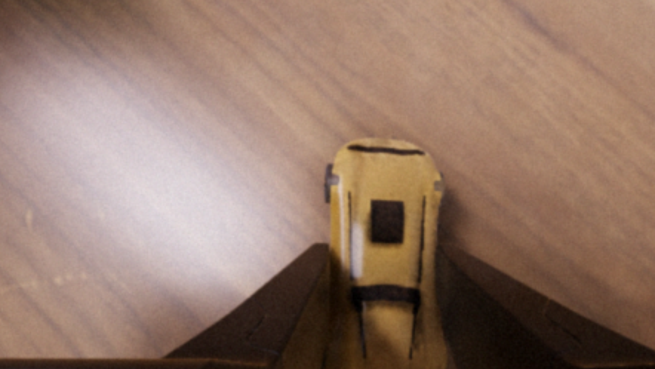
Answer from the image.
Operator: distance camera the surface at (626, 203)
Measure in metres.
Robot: 0.140 m
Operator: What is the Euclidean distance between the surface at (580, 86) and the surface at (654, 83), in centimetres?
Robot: 2.8 cm
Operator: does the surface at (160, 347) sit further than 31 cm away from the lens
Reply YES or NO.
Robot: NO
